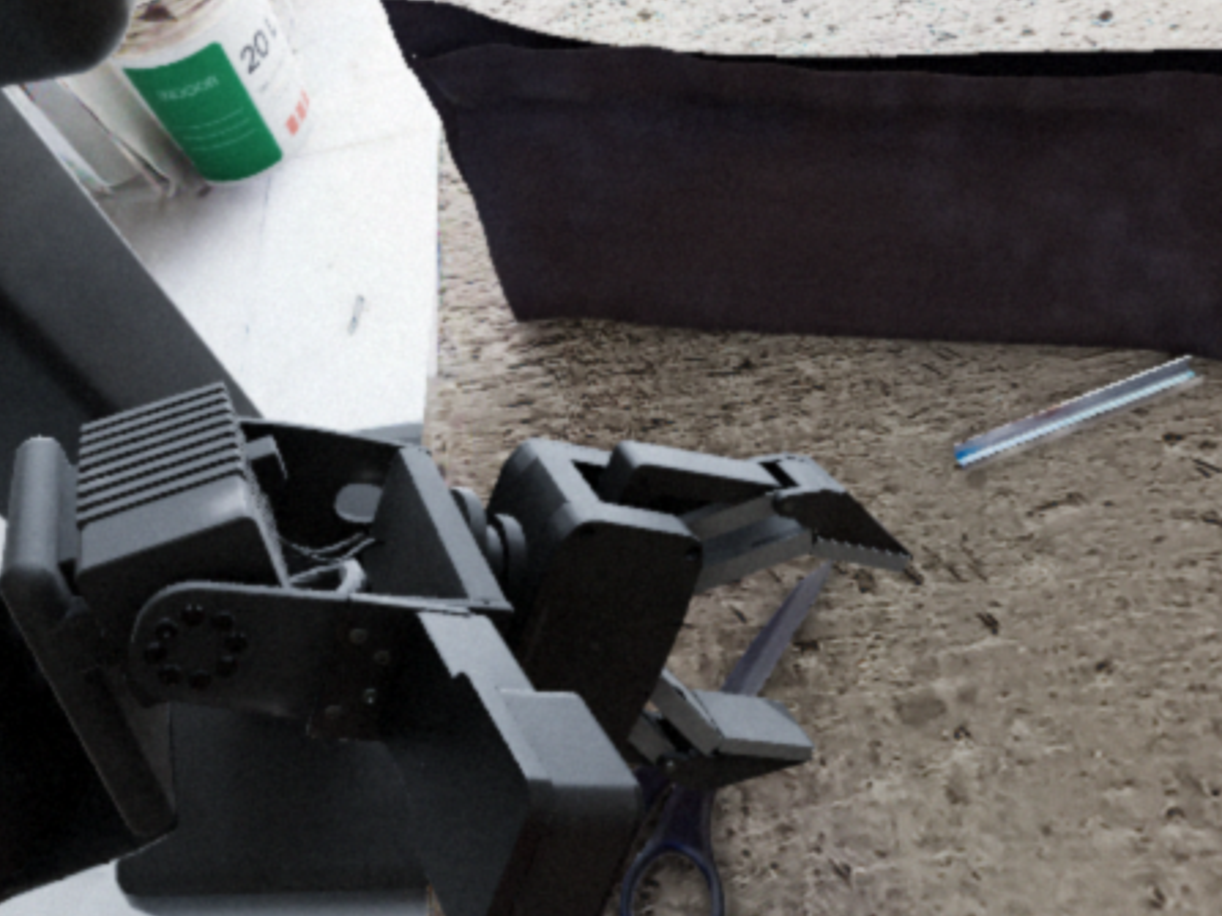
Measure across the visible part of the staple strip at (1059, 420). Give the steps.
Actual span ~ 12.0 cm
Opposite edges: (959, 459), (1191, 370)
Apparent span = sqrt((1191 - 959)**2 + (459 - 370)**2) = 248 px
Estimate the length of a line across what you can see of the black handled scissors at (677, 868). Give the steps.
Actual span ~ 3.9 cm
Opposite edges: (628, 868), (718, 868)
Apparent span = 718 - 628 = 90 px
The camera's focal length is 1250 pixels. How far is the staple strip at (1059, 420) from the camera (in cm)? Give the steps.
Depth = focal length * actual span / apparent span = 1250 * 12.0 / 248 = 60.5 cm
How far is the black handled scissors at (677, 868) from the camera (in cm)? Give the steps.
Depth = focal length * actual span / apparent span = 1250 * 3.9 / 90 = 54.2 cm
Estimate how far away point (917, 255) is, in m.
0.607
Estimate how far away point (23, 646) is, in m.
0.333
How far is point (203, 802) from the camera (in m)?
1.319
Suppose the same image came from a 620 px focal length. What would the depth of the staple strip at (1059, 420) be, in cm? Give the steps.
Depth = focal length * actual span / apparent span = 620 * 12.0 / 248 = 30.0 cm
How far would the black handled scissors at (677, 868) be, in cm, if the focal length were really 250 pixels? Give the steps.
Depth = focal length * actual span / apparent span = 250 * 3.9 / 90 = 10.8 cm
